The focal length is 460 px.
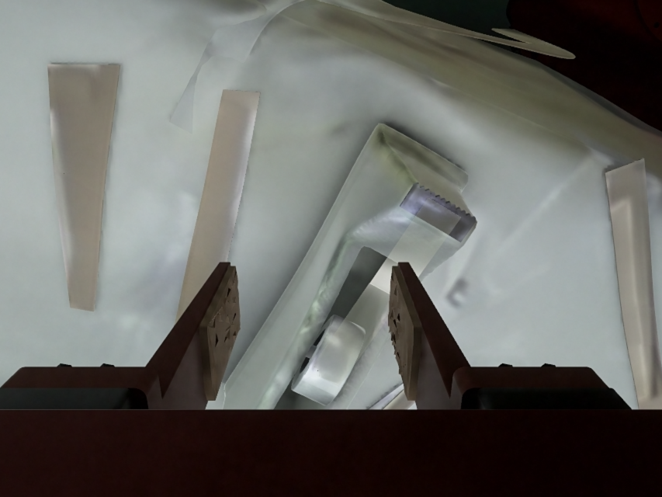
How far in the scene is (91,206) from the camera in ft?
0.980

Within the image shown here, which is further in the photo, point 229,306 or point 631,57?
point 631,57

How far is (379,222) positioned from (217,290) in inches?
4.21

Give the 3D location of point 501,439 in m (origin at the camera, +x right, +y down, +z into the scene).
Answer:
(0.024, 0.027, 0.064)

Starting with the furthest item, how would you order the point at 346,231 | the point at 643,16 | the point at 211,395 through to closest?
the point at 643,16
the point at 346,231
the point at 211,395

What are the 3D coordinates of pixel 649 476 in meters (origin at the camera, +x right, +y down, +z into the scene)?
(0.040, 0.029, 0.059)

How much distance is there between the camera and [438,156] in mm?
286

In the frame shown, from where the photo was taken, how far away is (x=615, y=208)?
0.305 m

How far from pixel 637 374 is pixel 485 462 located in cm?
36.9

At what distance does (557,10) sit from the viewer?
0.750 m

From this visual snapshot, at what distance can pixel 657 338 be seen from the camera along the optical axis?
342mm

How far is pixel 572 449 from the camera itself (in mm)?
63

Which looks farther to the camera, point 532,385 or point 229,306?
point 229,306

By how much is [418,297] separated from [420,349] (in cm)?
1.7

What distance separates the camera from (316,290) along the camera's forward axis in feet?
0.831

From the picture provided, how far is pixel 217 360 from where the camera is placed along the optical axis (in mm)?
121

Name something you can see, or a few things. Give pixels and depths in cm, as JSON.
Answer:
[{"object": "tan strip", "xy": [634, 286], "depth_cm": 32.7}]
